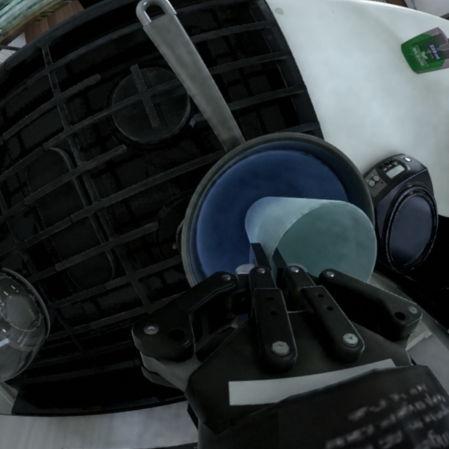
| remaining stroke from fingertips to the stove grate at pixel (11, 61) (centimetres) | 12.6 |
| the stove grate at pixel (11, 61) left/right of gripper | left |
